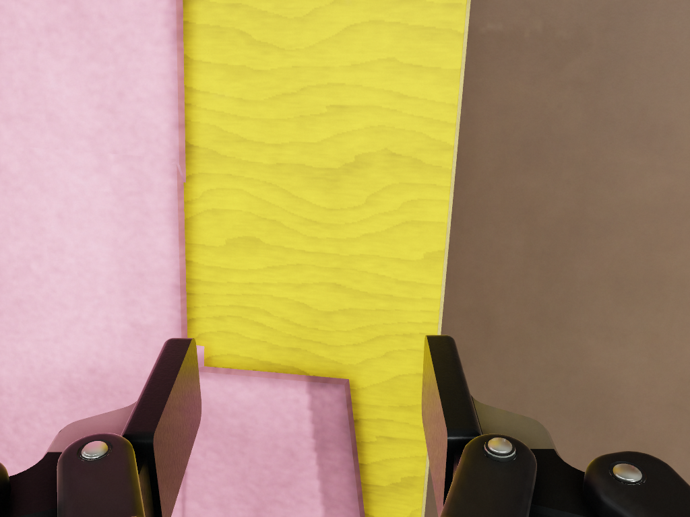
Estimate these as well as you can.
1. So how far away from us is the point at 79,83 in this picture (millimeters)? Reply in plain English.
The point at 79,83 appears at a camera distance of 221 millimeters.
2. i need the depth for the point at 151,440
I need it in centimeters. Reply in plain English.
From the lens, the point at 151,440 is about 12.3 centimeters away.
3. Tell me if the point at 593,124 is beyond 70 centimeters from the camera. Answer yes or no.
No
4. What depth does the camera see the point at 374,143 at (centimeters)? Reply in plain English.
The point at 374,143 lies at roughly 21.2 centimeters from the camera.
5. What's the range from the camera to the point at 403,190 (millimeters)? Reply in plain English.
Looking through the camera, the point at 403,190 is about 213 millimeters away.
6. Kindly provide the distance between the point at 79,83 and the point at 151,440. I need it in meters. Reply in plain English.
In the real scene, the point at 79,83 and the point at 151,440 are separated by 0.139 meters, point to point.
